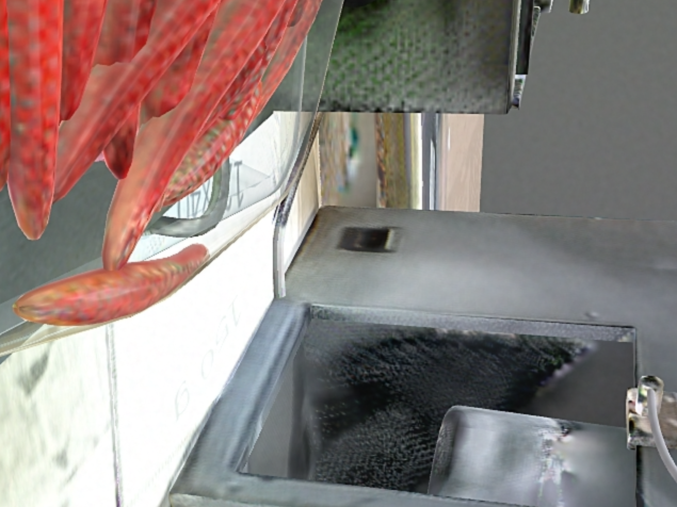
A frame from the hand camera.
The surface at 293,418 lies at roughly 0.634 m from the camera.
The z-distance from the camera to the surface at 225,460 is 0.497 m.
The depth of the surface at 268,441 is 0.581 m.
The photo places the surface at 648,311 at a depth of 0.579 m.
From the lens, the surface at 277,444 is about 0.602 m away.
The z-distance from the camera to the surface at 512,22 is 0.259 m.
